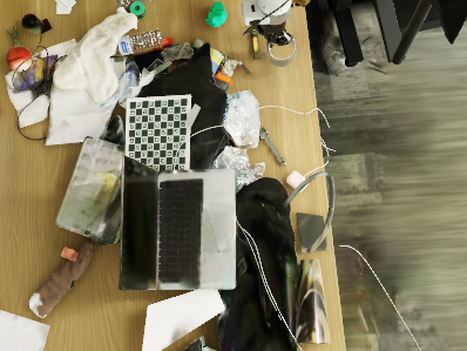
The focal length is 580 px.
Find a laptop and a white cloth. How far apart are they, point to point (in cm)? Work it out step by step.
Laptop: at (200, 224), depth ≈ 166.8 cm
White cloth: at (82, 73), depth ≈ 186.9 cm
Difference across the image ≈ 61.0 cm
Depth difference = 186.9 - 166.8 = 20.1 cm
Straight-line distance = sqrt(difference across the image^2 + depth difference^2) = sqrt(61.0^2 + 20.1^2) = 64.2 cm
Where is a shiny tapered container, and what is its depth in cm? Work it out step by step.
Position in the image: (311, 292)
Edge pixels: (312, 259), (312, 343)
Size in the image = 343 - 259 = 84 px
True size ≈ 23.6 cm
Distance = focal length * true size / size in the image = 580 * 23.6 / 84 = 163.0 cm
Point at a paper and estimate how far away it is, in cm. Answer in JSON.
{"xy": [25, 99], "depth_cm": 191.6}
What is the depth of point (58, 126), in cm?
186.5
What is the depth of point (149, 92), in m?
1.764
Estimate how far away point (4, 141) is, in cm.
189.9
